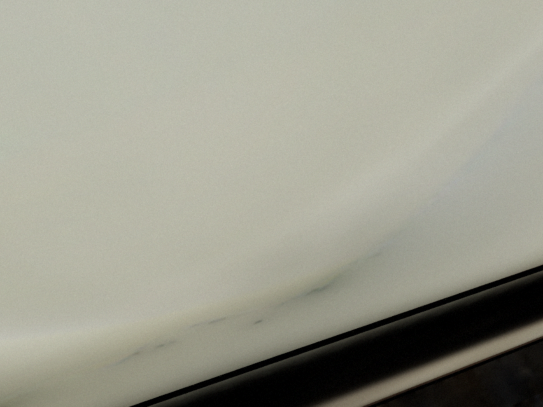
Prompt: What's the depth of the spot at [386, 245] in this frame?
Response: Around 20 cm

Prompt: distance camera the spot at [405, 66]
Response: Around 11 cm

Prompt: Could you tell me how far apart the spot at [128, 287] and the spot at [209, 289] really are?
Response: Around 3 cm

